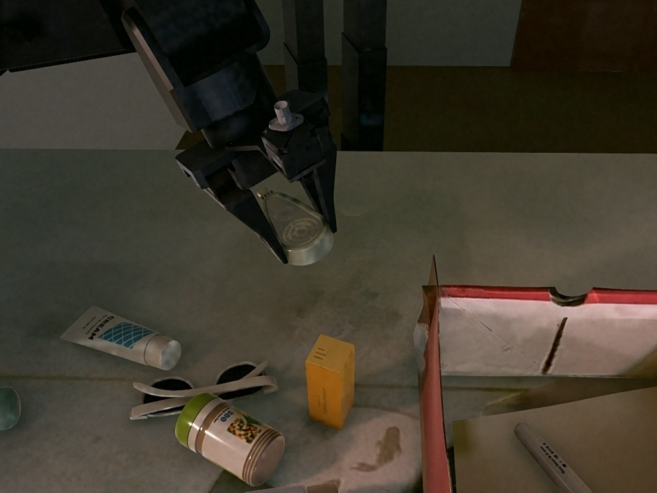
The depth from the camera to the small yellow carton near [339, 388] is 48.3 cm.
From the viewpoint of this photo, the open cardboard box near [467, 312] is 50.3 cm away.
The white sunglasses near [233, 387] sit 52.9 cm from the camera.
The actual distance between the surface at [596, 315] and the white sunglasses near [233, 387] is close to 29.1 cm.
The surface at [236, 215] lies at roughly 42.8 cm from the camera.
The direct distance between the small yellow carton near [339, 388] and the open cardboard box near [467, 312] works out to 11.5 cm.
